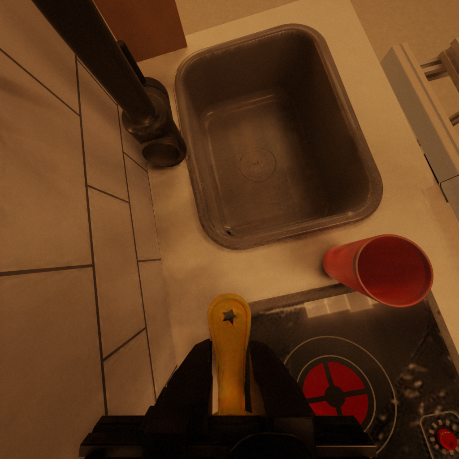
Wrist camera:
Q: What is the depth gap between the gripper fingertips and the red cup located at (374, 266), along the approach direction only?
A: About 1.9 cm along the axis.
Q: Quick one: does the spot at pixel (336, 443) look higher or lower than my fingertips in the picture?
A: The spot at pixel (336, 443) is lower in the picture.
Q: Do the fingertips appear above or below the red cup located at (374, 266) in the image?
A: In the image, the fingertips are below the red cup located at (374, 266).
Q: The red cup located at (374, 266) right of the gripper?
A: Yep.
